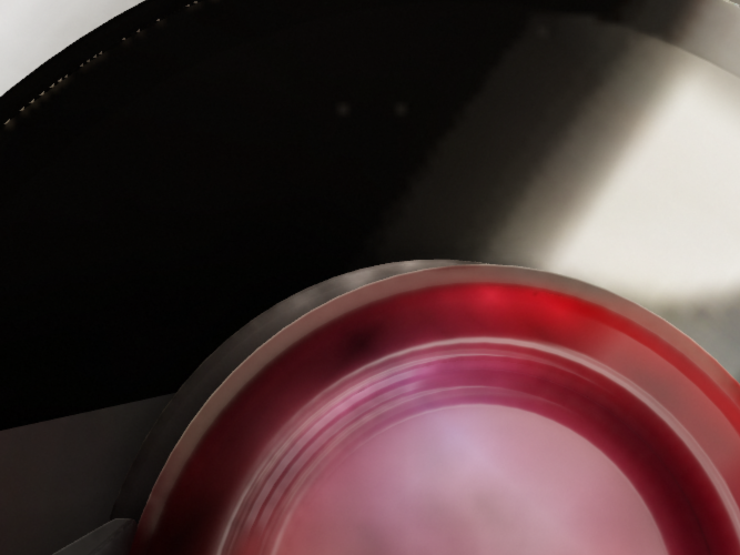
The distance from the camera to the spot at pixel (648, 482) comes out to ten centimetres.
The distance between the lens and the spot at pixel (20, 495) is fourteen centimetres.
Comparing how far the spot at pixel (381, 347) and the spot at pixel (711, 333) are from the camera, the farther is the spot at pixel (711, 333).
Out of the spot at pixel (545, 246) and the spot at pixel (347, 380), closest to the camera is the spot at pixel (347, 380).
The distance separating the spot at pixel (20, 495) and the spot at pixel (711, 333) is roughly twelve centimetres.
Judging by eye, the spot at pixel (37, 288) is sixteen centimetres from the camera.
